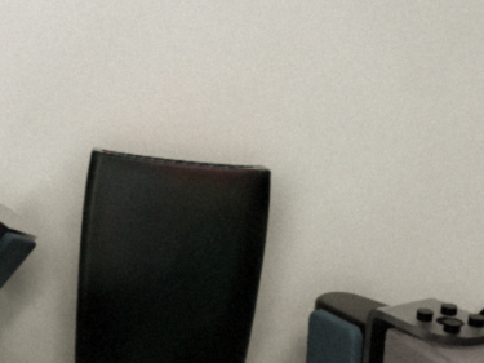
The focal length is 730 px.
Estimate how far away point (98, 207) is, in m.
0.190
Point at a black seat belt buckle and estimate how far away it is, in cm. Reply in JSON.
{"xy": [174, 341], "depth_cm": 19.7}
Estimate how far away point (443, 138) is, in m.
0.232
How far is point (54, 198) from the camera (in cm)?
22.2
